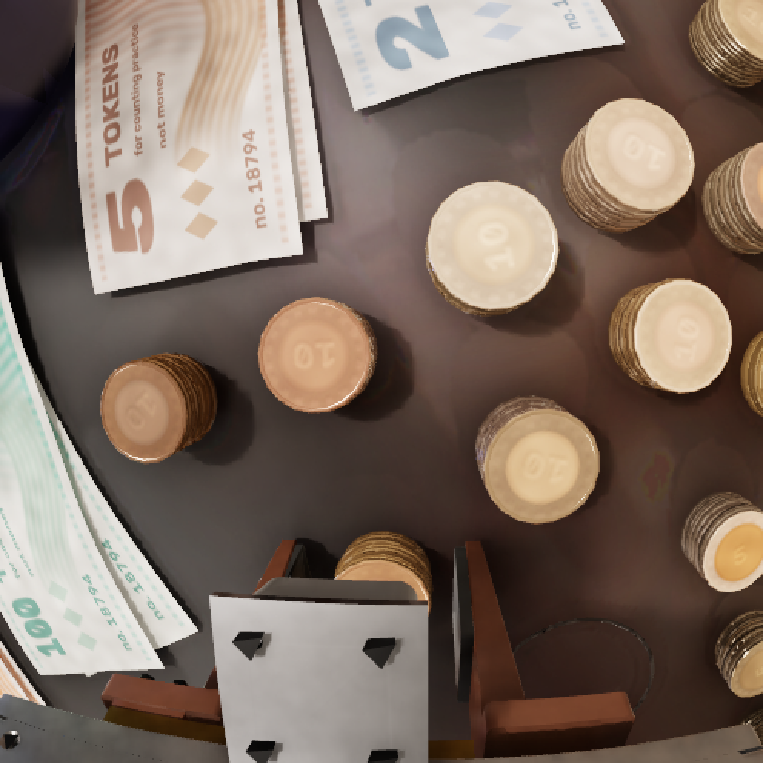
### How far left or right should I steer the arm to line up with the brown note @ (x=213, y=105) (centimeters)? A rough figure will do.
5 cm left.

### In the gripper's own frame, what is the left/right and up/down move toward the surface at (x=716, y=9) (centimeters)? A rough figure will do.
9 cm right, 17 cm up.

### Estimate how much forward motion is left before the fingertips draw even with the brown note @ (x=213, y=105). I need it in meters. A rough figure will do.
0.02 m.

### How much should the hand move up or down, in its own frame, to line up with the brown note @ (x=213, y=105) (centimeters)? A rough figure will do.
13 cm up.

